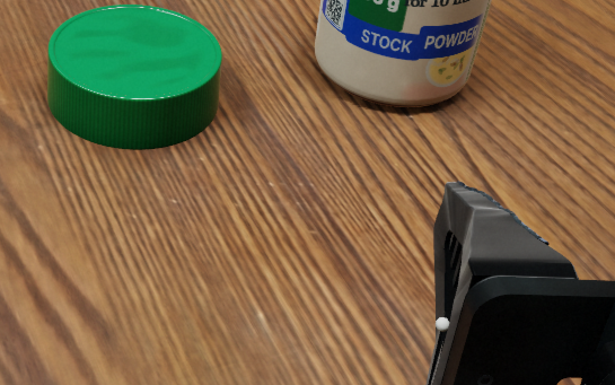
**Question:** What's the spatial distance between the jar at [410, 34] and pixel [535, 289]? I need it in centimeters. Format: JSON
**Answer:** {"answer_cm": 23.5}

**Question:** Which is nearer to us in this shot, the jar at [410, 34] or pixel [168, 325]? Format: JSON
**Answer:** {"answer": "pixel [168, 325]"}

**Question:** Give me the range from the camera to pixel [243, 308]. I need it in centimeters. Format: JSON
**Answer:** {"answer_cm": 35.7}

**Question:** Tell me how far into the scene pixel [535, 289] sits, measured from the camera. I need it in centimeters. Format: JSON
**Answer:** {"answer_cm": 20.4}

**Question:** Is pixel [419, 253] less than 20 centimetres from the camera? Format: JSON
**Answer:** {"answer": false}

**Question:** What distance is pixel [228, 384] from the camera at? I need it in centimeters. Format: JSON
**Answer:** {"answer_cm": 33.2}

